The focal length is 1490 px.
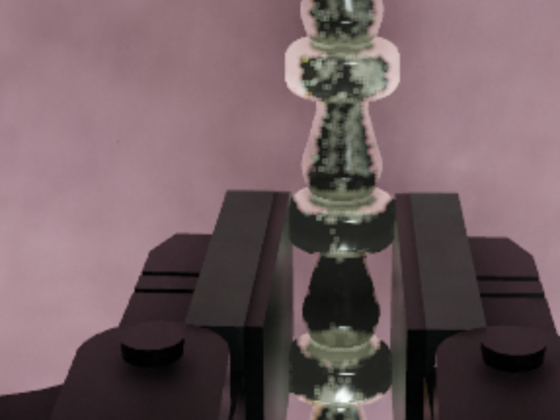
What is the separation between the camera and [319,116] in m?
0.151

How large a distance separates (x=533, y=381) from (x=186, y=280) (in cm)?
4.3

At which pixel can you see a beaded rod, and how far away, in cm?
(350,364), 15.4 cm

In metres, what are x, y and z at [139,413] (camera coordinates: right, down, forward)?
(-0.010, 0.015, 0.108)

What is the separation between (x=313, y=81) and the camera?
146 mm

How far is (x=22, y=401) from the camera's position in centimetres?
12.0

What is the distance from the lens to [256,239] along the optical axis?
0.466 ft

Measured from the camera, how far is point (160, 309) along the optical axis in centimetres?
13.7

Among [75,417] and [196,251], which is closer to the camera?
[75,417]

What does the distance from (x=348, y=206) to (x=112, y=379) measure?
4.5cm

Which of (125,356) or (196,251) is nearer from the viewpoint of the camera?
(125,356)

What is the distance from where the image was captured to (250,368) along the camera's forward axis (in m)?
0.125

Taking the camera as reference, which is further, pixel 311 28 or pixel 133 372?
pixel 311 28

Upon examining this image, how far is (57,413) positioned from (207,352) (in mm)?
14

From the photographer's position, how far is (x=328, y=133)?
0.492 ft

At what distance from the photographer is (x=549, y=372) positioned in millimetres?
113

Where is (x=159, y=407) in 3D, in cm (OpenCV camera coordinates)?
(-0.9, 1.4, 10.8)

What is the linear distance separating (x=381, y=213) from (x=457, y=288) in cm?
2.2
